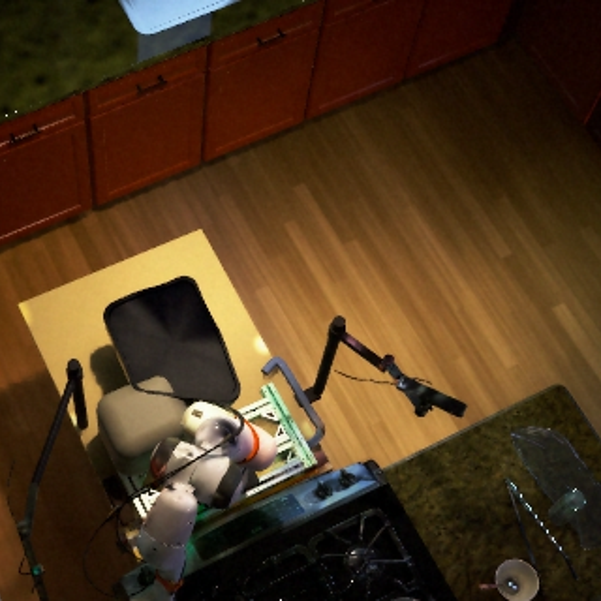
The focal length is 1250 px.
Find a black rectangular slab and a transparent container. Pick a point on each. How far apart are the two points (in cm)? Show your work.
Black rectangular slab: at (181, 327), depth ≈ 344.5 cm
Transparent container: at (558, 461), depth ≈ 344.3 cm
Gap across the image ≈ 110.4 cm
Depth gap = 344.5 − 344.3 = 0.2 cm
Total distance = √(gap across the image² + depth gap²) = √(110.4² + 0.2²) = 110.4 cm
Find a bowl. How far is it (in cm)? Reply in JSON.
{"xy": [511, 571], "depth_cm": 329.4}
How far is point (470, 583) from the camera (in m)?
3.295
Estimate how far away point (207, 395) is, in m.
3.363
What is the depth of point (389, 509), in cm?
337.3
